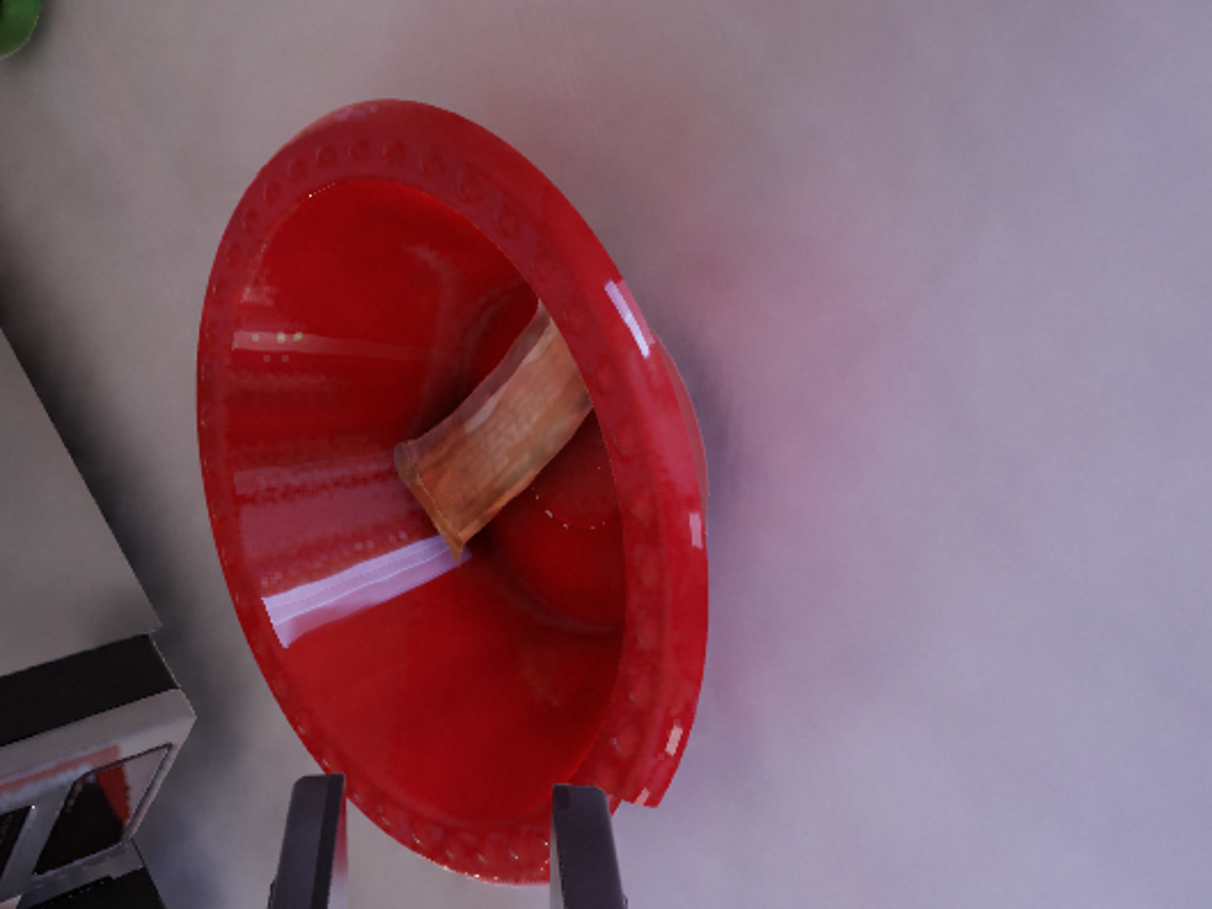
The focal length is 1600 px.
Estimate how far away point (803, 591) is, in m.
0.29
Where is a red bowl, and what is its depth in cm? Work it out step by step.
Location: (367, 239)
Edges: (259, 172), (639, 805)
Apparent span = √((639 - 259)² + (805 - 172)²) = 738 px
Real span ≈ 14.1 cm
Distance from the camera = focal length · real span / apparent span = 1600 · 14.1 / 738 = 30.6 cm
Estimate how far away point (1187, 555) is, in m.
0.23
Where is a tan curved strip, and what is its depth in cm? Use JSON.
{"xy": [546, 383], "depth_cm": 32.0}
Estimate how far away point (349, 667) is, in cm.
34.8
